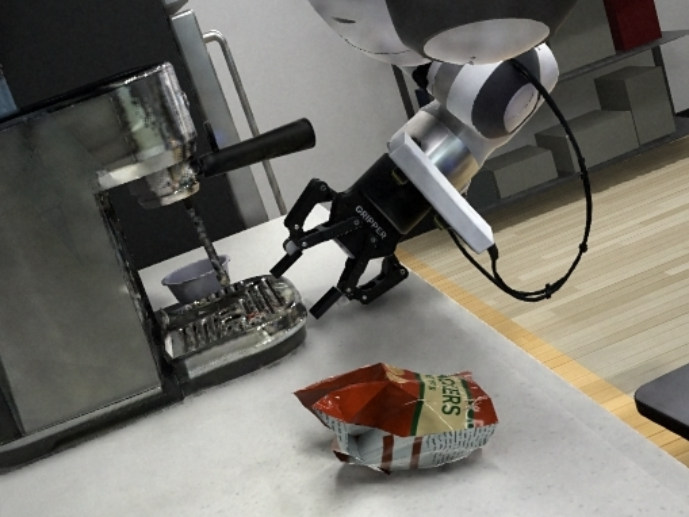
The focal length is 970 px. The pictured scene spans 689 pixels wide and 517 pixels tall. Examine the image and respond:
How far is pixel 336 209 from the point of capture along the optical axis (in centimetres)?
98.2

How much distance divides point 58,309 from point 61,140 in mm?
151

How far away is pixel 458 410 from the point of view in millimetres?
615

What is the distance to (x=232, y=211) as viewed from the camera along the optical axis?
160.5 centimetres

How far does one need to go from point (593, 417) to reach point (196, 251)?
99.4 centimetres

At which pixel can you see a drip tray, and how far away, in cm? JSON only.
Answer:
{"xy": [205, 359], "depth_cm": 90.6}

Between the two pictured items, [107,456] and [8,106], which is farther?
[8,106]

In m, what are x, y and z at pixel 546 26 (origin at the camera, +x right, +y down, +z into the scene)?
(0.106, -0.122, 0.516)

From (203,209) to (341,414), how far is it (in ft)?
3.33

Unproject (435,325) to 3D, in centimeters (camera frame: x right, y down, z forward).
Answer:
(8.3, 6.2, 89.2)

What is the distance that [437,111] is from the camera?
97.6cm

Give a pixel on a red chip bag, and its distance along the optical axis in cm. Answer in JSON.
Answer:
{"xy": [401, 416], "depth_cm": 62.3}

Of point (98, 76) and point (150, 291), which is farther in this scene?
point (98, 76)

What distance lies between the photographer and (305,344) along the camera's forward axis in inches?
37.70

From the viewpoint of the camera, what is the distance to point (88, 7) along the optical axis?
4.902 feet

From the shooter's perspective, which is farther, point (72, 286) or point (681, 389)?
point (72, 286)

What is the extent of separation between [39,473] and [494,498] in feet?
1.51

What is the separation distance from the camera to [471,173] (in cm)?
99.2

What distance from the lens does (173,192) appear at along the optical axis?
2.981 feet
